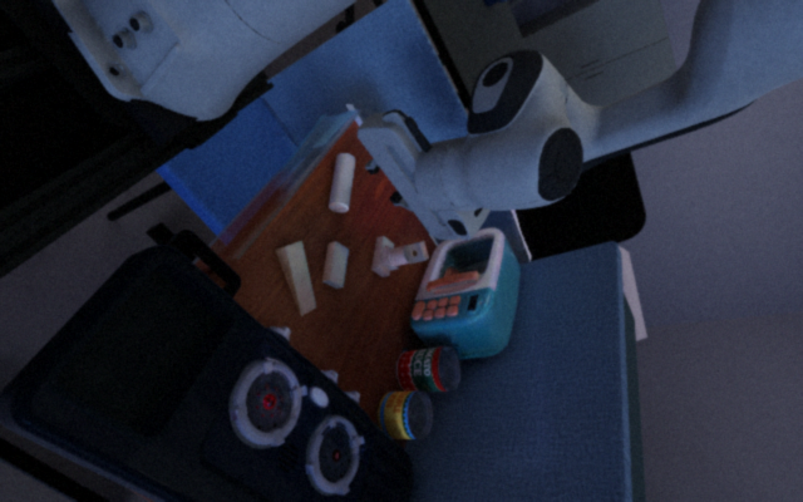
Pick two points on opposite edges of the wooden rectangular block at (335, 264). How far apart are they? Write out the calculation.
Actual span ≈ 6.3 cm
Endpoints: (332, 285), (339, 243)
Span in the image = √((339 - 332)² + (285 - 243)²) = 43 px
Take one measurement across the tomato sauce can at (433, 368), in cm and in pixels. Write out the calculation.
Actual span ≈ 10.3 cm
Endpoints: (396, 368), (460, 368)
Span in the image = 460 - 396 = 64 px
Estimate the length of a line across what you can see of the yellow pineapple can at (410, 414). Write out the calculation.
Actual span ≈ 8.6 cm
Endpoints: (376, 414), (432, 414)
Span in the image = 432 - 376 = 56 px
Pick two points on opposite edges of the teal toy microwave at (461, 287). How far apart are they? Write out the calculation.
Actual span ≈ 17.1 cm
Endpoints: (424, 275), (516, 306)
Span in the image = √((516 - 424)² + (306 - 275)²) = 97 px
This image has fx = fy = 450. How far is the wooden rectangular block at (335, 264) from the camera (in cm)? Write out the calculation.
Depth = focal length · actual span / span in the image = 450 · 6.3 / 43 = 65.9 cm
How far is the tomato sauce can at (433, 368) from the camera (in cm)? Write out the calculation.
Depth = focal length · actual span / span in the image = 450 · 10.3 / 64 = 72.4 cm
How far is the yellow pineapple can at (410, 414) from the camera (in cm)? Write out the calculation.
Depth = focal length · actual span / span in the image = 450 · 8.6 / 56 = 69.1 cm
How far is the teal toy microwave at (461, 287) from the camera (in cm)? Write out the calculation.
Depth = focal length · actual span / span in the image = 450 · 17.1 / 97 = 79.3 cm
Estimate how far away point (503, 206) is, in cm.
47.7
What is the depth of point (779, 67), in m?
0.335
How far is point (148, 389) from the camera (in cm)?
40.4
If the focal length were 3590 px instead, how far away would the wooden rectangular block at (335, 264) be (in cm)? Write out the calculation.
Depth = focal length · actual span / span in the image = 3590 · 6.3 / 43 = 526.0 cm
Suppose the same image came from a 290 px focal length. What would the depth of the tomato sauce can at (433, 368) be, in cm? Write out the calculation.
Depth = focal length · actual span / span in the image = 290 · 10.3 / 64 = 46.7 cm
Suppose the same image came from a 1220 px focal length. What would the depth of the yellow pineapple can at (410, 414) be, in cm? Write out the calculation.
Depth = focal length · actual span / span in the image = 1220 · 8.6 / 56 = 187.4 cm
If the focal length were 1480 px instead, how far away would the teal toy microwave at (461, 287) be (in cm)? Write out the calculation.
Depth = focal length · actual span / span in the image = 1480 · 17.1 / 97 = 260.9 cm
